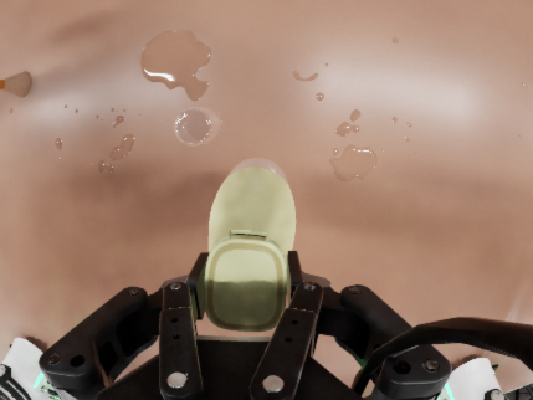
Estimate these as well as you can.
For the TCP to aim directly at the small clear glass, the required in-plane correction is 2.3 in to the left and 2.9 in up.
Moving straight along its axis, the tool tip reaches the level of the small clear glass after 6.2 in.
